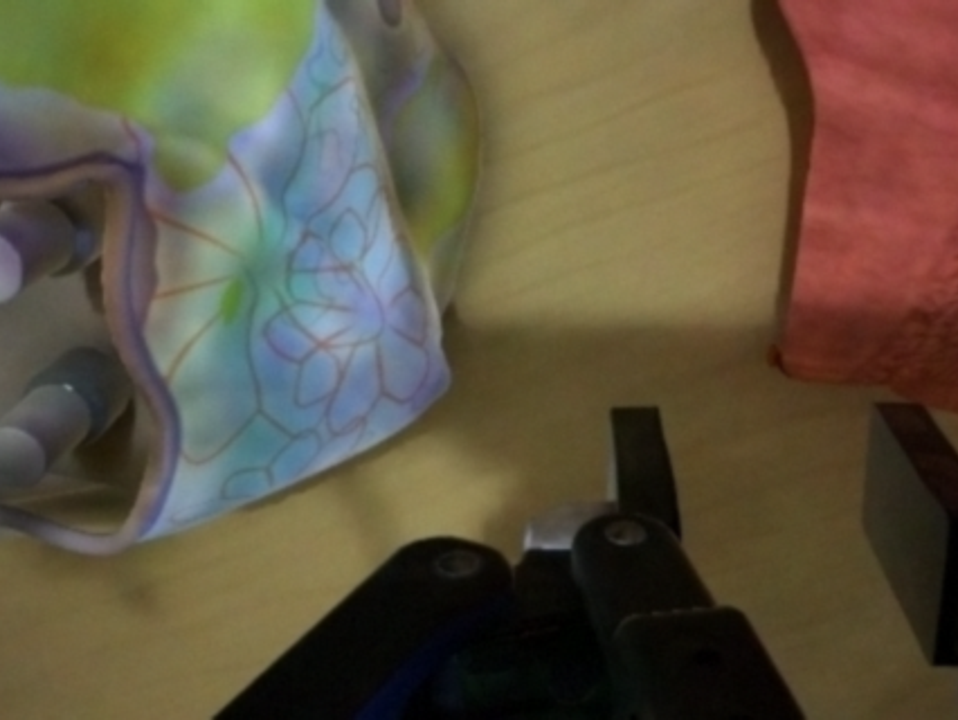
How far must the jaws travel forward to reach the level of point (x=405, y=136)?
10.6 centimeters
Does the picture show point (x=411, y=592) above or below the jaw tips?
below
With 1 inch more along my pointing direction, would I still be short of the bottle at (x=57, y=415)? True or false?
true
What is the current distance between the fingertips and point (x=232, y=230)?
10.4 centimeters
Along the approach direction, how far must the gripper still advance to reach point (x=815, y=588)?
14.3 centimeters
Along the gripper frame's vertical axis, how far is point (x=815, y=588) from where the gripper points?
down by 11.1 centimeters
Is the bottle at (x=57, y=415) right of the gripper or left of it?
left
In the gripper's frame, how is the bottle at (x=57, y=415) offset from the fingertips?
left by 13.9 centimeters; down by 2.2 centimeters; forward by 6.7 centimeters
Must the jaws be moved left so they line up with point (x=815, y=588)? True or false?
false
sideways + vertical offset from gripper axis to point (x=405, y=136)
left by 6.7 centimeters; up by 3.2 centimeters
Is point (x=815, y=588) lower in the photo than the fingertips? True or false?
true
